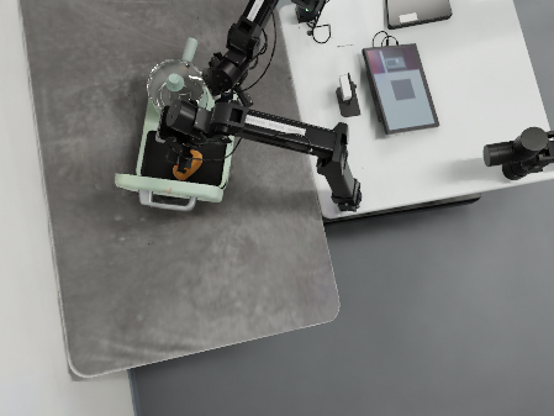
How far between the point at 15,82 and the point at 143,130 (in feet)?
1.25

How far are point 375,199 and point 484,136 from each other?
1.236 ft

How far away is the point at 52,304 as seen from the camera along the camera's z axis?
1.42 meters

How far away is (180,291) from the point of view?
1.47 m

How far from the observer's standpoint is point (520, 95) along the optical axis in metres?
1.61

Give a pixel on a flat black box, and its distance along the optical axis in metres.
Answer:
(413,5), 1.660 metres

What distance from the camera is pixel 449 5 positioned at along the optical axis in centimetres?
165.9

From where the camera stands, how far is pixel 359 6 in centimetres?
168.3

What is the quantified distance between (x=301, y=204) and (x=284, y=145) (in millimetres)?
466

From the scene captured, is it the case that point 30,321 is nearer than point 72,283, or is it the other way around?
point 30,321

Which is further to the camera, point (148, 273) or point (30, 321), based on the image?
point (148, 273)

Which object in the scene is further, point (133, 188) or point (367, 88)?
point (367, 88)

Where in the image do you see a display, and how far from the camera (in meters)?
(409,99), 1.576 meters

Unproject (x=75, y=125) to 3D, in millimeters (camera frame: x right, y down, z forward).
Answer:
(-597, -244, 1573)

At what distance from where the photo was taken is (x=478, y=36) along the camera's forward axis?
1.66m

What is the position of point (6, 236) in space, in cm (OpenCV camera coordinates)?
(-63.2, 6.7, 122.5)

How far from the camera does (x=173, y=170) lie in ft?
4.83

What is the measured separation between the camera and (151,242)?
150.2cm

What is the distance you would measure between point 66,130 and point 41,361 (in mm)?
676
